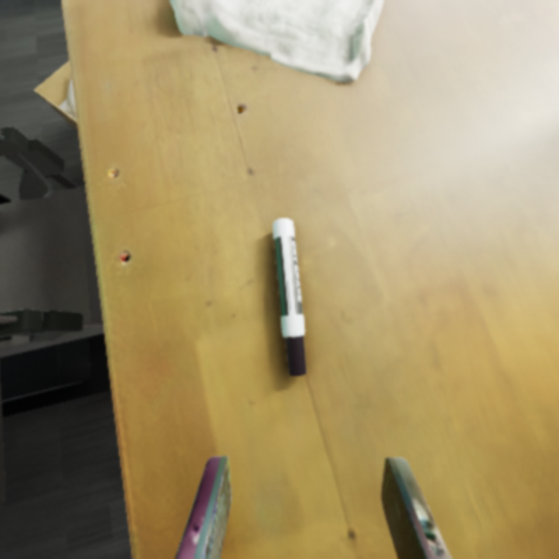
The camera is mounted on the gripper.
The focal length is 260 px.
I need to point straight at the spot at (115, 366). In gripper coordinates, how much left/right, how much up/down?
5.5 inches left; 1.2 inches down.
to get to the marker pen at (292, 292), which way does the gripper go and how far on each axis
0.2 inches left; 0.9 inches up; 4.5 inches forward.
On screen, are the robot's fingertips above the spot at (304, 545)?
Yes.
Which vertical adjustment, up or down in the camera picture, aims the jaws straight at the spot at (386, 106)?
Up.
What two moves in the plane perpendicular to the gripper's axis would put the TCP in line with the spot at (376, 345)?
2.4 inches right; 0.8 inches down.
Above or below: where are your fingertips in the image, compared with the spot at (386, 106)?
Below.
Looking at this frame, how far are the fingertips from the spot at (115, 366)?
6.9 inches.
